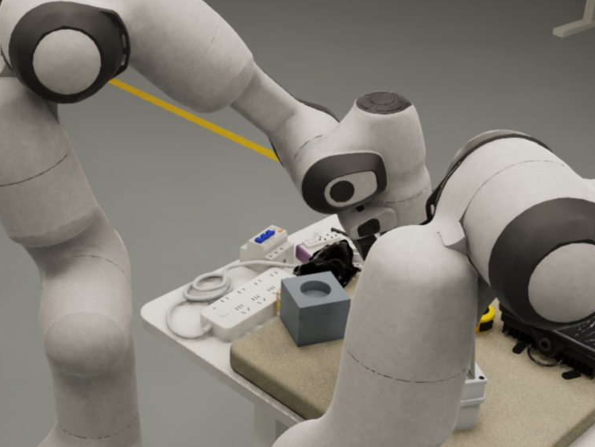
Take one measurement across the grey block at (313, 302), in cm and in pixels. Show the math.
True span ~ 12.0 cm
Opposite edges: (309, 274), (321, 342)
Span in pixels = sqrt((321 - 309)**2 + (342 - 274)**2) = 69 px
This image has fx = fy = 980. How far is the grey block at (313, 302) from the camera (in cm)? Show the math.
Distance from the camera = focal length * true span / span in pixels = 980 * 12.0 / 69 = 170.4 cm
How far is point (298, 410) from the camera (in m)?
1.552
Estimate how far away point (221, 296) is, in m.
1.822
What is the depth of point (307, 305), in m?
1.603
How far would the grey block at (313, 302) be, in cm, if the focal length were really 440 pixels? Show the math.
Distance from the camera = focal length * true span / span in pixels = 440 * 12.0 / 69 = 76.5 cm
